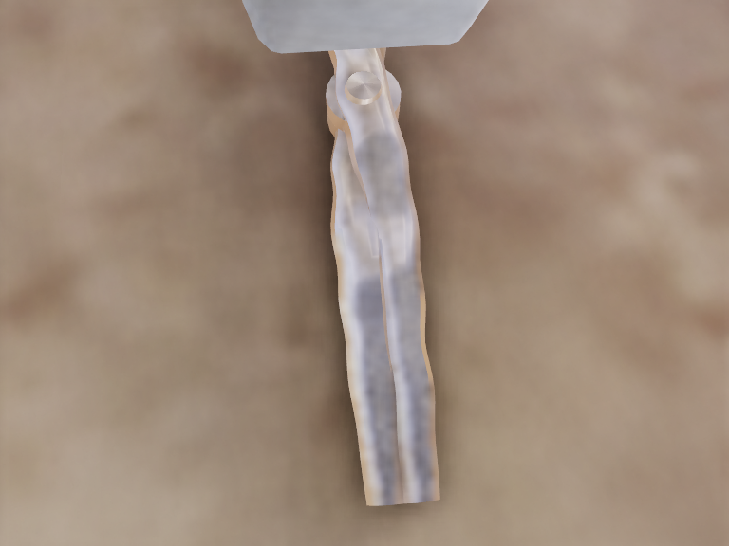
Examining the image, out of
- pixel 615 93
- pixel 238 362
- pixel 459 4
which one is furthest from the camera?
pixel 615 93

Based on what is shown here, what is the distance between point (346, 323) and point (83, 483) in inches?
2.57

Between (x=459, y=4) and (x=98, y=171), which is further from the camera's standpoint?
(x=98, y=171)

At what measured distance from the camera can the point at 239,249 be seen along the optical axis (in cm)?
13.1

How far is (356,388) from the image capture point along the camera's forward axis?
0.105 m

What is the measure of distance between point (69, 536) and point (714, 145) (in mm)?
182

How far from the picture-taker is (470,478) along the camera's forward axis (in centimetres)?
11.5

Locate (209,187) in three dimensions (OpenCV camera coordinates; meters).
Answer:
(-0.040, -0.022, 0.136)

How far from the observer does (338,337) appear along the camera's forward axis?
124mm

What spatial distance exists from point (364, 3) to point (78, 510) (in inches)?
4.38

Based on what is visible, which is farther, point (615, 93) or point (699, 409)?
point (615, 93)

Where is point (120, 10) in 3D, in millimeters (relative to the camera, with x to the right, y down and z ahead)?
(-70, -75, 153)

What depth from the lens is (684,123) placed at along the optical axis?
14.7cm

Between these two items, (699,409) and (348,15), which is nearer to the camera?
(348,15)

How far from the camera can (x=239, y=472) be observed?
0.374 ft

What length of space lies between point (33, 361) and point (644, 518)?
138mm

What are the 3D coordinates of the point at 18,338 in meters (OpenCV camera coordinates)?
(-0.079, 0.015, 0.122)

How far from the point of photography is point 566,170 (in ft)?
0.461

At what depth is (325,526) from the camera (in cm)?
11.1

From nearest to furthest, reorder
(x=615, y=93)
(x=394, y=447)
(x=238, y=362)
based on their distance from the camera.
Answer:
(x=394, y=447), (x=238, y=362), (x=615, y=93)

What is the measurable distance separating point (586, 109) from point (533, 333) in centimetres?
6.7

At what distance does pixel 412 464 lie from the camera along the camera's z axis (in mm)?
100
